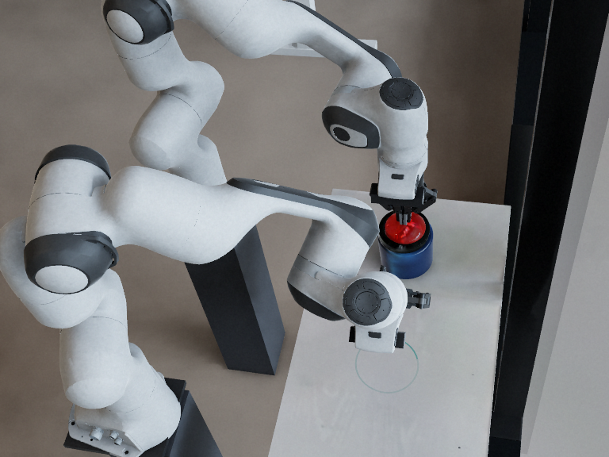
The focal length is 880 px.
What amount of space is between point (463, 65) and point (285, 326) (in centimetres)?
119.7

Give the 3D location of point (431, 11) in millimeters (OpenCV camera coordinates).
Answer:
(480, -819, 3311)

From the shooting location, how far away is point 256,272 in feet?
7.177

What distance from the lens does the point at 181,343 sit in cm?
259.6

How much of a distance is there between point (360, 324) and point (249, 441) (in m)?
1.226

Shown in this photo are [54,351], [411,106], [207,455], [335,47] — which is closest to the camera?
[411,106]

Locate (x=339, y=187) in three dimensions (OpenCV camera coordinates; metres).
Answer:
(0.115, -0.134, 2.869)

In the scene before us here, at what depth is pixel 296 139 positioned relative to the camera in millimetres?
3013

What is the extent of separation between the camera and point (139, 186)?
1142 millimetres

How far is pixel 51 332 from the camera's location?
267.1 centimetres

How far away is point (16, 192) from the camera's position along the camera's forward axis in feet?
9.904

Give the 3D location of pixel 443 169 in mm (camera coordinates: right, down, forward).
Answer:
(454, -193, 2864)

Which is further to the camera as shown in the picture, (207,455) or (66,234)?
(207,455)

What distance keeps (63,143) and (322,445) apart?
191.5cm

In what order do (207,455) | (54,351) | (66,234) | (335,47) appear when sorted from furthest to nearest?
1. (54,351)
2. (207,455)
3. (335,47)
4. (66,234)

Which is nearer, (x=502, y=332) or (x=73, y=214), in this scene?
(x=73, y=214)

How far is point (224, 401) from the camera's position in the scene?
247.1cm

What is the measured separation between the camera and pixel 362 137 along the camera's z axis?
1.460 meters

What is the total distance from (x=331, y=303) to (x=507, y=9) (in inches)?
90.31

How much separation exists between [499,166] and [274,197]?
1740mm

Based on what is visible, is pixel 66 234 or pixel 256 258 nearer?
pixel 66 234

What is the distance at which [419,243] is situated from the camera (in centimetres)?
169.0

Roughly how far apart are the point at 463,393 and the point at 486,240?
1.142 feet
